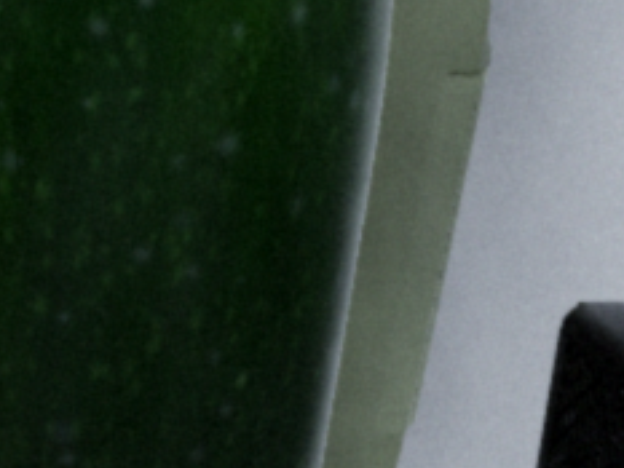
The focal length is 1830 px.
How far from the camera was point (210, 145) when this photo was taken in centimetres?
14.5

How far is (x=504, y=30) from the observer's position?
0.25 meters

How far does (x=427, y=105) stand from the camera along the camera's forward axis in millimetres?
194

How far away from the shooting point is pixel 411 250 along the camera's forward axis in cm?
20.3

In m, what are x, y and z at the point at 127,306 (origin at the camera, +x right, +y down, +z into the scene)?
(-0.015, 0.006, 0.152)

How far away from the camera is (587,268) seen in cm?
27.4

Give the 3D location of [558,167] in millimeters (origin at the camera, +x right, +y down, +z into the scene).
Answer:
(34, -9, 264)

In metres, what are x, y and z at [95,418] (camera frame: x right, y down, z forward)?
(-0.019, 0.016, 0.157)

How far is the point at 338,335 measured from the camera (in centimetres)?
16.7

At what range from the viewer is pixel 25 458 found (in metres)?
0.16

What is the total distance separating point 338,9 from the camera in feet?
0.47

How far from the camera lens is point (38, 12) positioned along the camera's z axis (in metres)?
0.14
